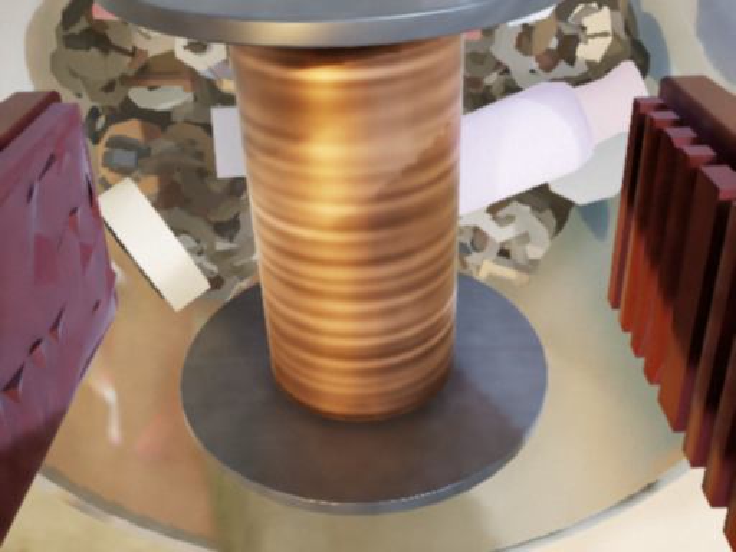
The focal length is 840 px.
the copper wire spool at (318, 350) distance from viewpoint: 11.1 cm
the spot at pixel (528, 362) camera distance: 12.6 cm
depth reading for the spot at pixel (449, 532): 13.2 cm
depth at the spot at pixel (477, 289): 14.1 cm
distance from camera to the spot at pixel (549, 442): 13.5 cm
